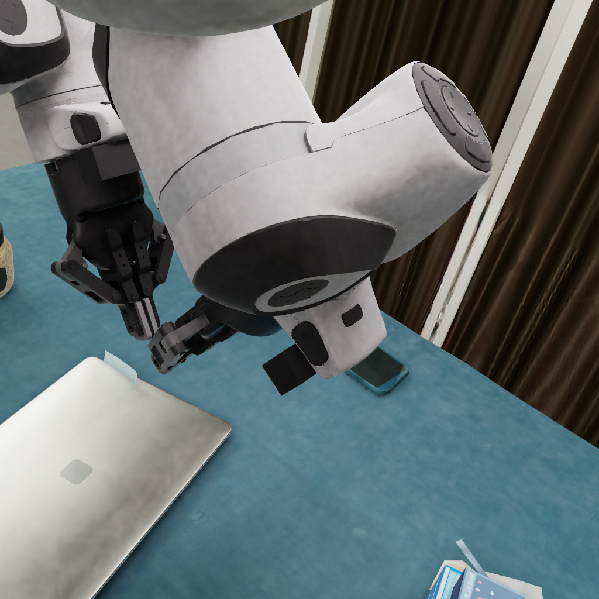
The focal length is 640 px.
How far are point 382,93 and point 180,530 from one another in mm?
496

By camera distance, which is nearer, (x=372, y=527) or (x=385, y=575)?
(x=385, y=575)

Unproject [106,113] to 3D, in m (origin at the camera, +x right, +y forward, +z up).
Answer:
(-0.144, 0.477, 0.138)

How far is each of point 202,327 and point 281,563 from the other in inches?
11.68

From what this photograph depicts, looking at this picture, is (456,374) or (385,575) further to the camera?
(456,374)

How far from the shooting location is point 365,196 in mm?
306

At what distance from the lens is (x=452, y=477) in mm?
777

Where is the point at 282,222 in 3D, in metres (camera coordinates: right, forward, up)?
(-0.007, 0.284, 0.034)

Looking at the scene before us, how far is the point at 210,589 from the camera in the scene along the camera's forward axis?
606 millimetres

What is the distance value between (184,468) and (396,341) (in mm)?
410

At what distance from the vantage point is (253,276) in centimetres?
29.5

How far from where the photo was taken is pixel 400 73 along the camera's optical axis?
0.33m

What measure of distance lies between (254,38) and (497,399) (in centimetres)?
72.4

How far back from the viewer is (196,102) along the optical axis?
295 mm

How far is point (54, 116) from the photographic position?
50.2 centimetres

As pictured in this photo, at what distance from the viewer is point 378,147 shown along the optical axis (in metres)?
0.31

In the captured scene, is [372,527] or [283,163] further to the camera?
[372,527]
